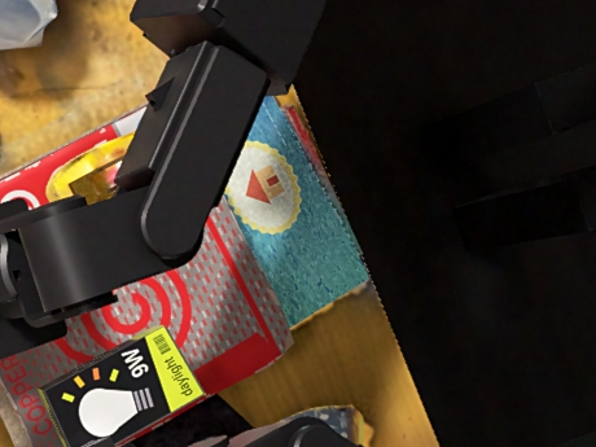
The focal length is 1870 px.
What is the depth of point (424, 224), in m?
2.056
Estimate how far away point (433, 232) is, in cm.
205.6
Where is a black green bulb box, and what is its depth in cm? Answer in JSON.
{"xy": [118, 391], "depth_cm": 137.3}
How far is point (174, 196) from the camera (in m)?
1.220
